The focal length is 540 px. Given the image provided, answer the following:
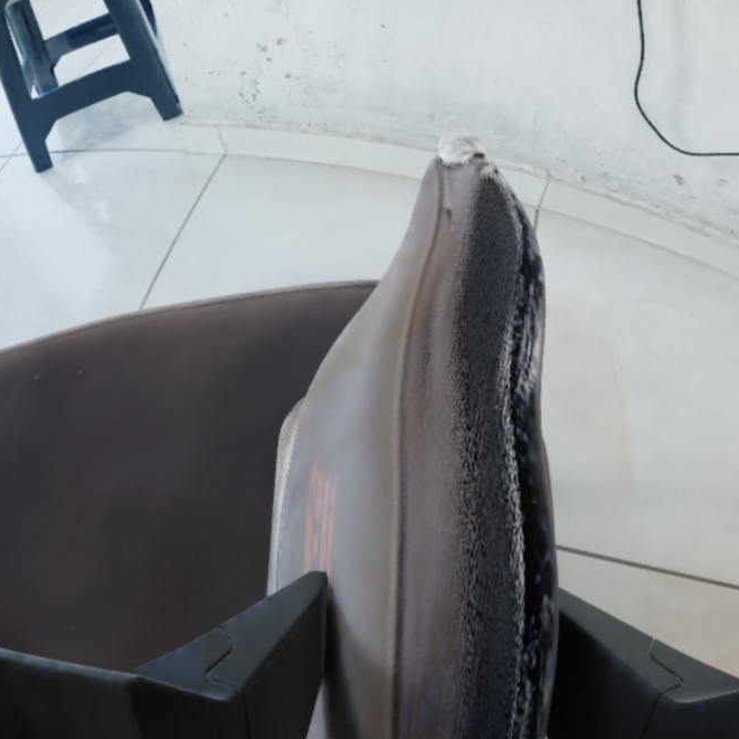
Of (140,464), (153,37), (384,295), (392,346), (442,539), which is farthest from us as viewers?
(153,37)

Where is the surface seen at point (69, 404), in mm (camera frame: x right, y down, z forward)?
(-167, 12, 274)

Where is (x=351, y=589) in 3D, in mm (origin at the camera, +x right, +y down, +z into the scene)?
(-3, 33, 77)

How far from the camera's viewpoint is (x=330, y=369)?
150 millimetres

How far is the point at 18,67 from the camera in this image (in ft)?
2.77

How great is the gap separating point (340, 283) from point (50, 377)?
177 mm

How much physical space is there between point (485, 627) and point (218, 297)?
0.28 meters

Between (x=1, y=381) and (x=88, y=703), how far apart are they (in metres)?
0.33

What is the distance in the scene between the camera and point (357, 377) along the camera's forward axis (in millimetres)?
109

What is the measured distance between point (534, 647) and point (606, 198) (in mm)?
975

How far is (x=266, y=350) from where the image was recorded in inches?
11.21

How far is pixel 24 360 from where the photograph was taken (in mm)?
292

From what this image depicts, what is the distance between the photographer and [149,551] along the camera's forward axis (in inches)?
9.34

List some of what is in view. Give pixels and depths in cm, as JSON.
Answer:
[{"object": "brown zip pouch", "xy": [452, 713], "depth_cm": 5.7}, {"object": "dark plastic stool", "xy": [123, 20], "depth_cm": 86.9}]

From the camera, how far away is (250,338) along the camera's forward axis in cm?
28.9

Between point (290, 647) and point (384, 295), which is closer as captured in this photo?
point (290, 647)

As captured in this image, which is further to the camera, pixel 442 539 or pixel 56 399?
pixel 56 399

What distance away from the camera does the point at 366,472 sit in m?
0.08
